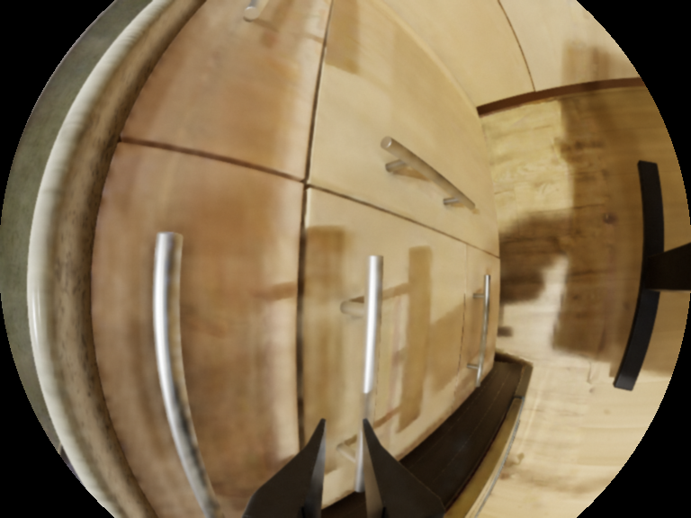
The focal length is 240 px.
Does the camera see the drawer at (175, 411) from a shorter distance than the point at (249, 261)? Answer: yep
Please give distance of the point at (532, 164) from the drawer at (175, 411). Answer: 913 mm
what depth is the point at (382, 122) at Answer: 222 mm
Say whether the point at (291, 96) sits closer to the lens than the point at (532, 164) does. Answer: yep
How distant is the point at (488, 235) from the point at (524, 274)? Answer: 274 mm
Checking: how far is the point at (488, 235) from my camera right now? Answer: 467 mm
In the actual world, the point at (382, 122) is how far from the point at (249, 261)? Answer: 196 mm
